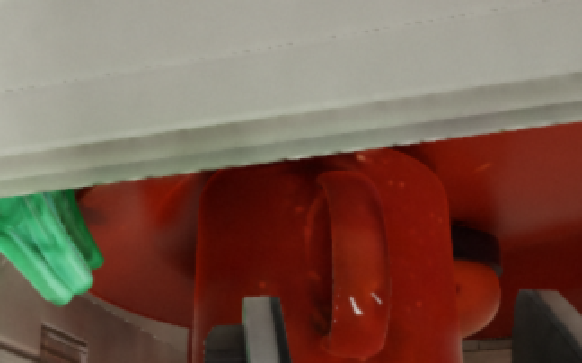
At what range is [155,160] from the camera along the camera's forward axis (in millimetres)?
196

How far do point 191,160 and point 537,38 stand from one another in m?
0.073

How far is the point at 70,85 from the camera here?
0.193m

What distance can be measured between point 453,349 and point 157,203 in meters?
0.096

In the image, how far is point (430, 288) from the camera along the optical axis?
0.258 meters

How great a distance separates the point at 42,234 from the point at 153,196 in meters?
0.048

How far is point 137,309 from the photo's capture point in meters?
0.358

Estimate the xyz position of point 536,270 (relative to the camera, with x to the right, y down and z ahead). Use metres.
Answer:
(0.099, 0.036, 0.384)

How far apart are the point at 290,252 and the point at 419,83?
0.289 ft

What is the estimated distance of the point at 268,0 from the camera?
18.9 cm

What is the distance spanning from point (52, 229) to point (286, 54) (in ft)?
0.270

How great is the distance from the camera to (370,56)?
0.179 m

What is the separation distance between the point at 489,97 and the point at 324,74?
0.031m

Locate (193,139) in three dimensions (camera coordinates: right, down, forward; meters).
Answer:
(-0.020, -0.009, 0.187)

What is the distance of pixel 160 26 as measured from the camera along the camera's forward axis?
0.193m

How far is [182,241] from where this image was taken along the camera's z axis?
330 millimetres

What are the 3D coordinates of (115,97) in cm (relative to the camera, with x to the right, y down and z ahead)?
(-3.7, -1.7, 19.0)

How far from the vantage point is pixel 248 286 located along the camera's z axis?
0.252 m
